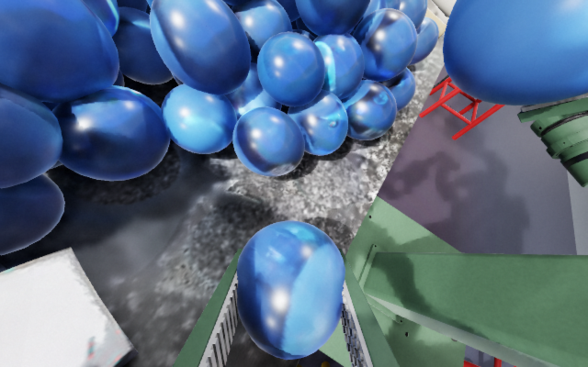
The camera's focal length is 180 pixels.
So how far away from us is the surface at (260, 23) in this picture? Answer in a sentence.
The surface at (260, 23) lies at roughly 154 mm from the camera.
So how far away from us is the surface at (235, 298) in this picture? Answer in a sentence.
The surface at (235, 298) lies at roughly 99 mm from the camera.
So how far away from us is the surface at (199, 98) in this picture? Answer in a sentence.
The surface at (199, 98) lies at roughly 146 mm from the camera.
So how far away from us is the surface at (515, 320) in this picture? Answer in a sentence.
The surface at (515, 320) lies at roughly 261 mm from the camera.
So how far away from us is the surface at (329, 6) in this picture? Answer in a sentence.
The surface at (329, 6) lies at roughly 148 mm from the camera.
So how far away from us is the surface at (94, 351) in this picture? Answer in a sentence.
The surface at (94, 351) lies at roughly 113 mm from the camera.
